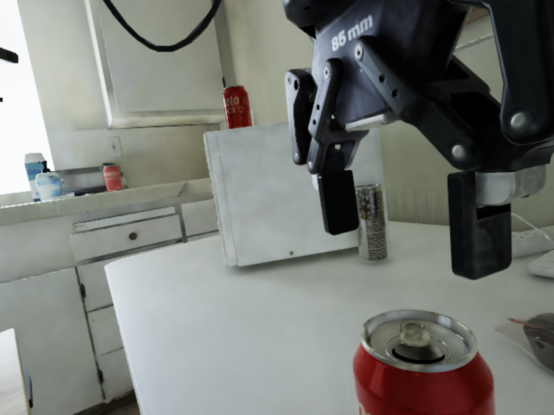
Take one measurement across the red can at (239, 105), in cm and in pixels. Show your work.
Real size ≈ 6.3 cm
Edge pixels: (224, 108), (249, 104)
Size in the image = √((249 − 224)² + (108 − 104)²) = 25 px
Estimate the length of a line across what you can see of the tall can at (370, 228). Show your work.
Real size ≈ 15.7 cm
Edge pixels: (367, 185), (374, 262)
Size in the image = √((374 − 367)² + (262 − 185)²) = 77 px
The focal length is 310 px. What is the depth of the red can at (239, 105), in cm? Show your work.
Distance = focal length × real size / size in the image = 310 × 6.3 / 25 = 78.1 cm
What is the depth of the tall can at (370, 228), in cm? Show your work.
Distance = focal length × real size / size in the image = 310 × 15.7 / 77 = 63.2 cm
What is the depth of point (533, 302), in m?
0.41
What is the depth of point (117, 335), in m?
1.34
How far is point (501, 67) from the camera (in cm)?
8.1
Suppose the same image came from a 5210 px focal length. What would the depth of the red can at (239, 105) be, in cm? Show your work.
Distance = focal length × real size / size in the image = 5210 × 6.3 / 25 = 1312.9 cm
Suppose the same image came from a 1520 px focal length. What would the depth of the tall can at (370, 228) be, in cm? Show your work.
Distance = focal length × real size / size in the image = 1520 × 15.7 / 77 = 309.9 cm
